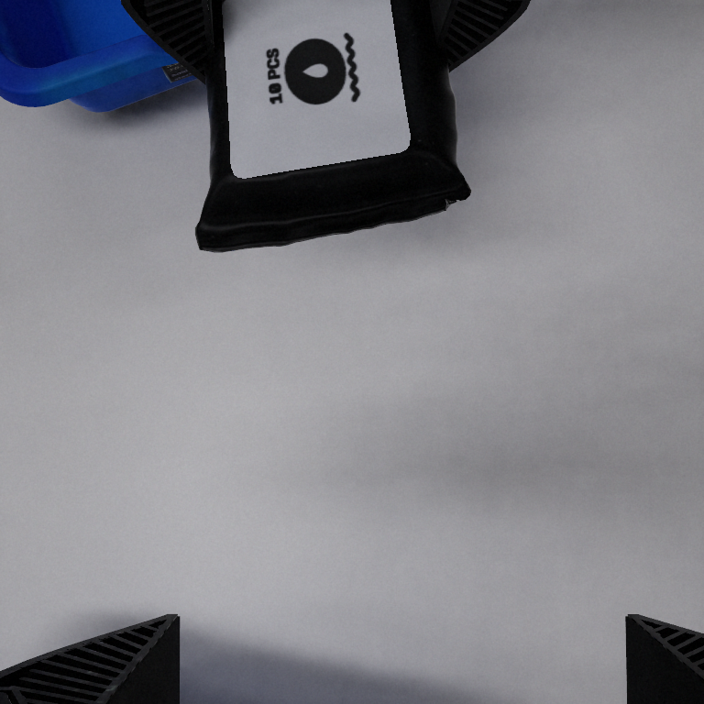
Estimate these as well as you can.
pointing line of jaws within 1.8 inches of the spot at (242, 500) no
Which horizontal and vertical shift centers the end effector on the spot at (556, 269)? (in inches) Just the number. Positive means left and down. -3.7, -4.8
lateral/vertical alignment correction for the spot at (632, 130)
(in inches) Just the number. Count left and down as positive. -5.4, -7.7
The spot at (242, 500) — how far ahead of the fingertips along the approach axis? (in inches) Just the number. 7.5
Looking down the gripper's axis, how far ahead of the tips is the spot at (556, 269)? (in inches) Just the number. 7.8
